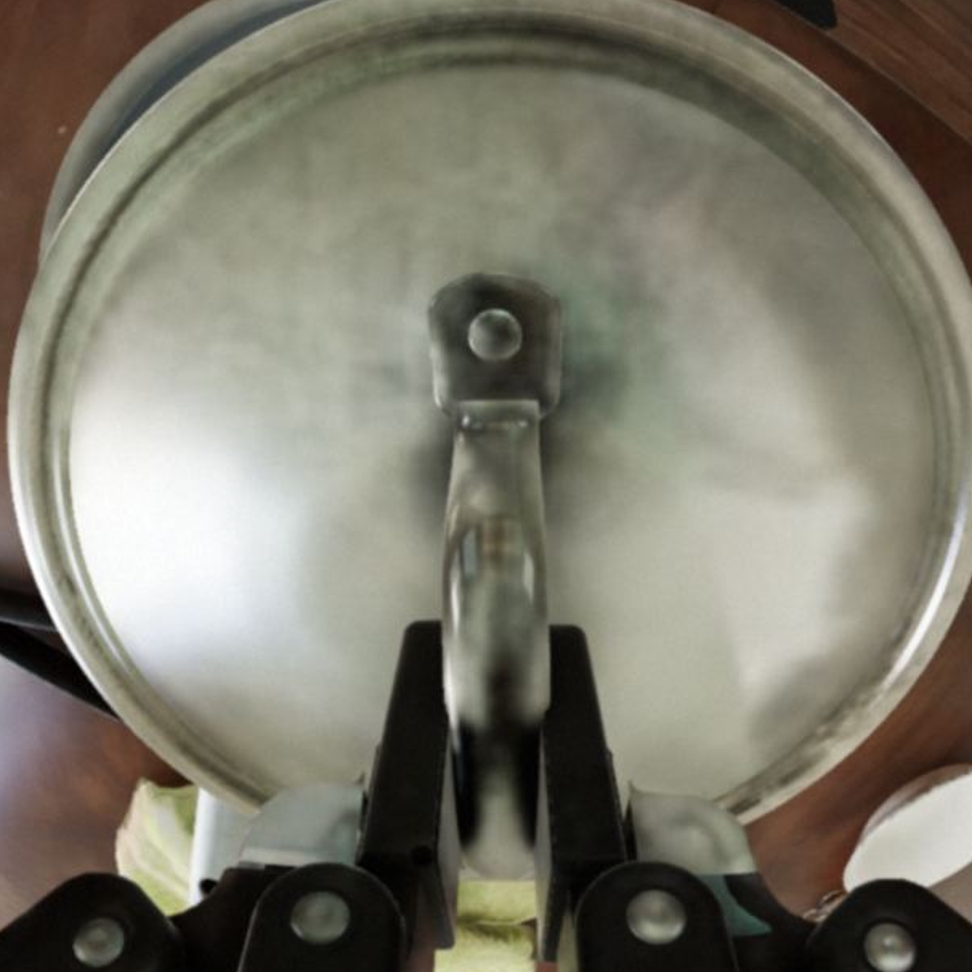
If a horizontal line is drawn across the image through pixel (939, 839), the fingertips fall above it.
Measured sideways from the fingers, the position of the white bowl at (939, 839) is 0.308 m right.
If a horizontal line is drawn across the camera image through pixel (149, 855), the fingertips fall above it.
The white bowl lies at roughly 0.366 m from the camera.
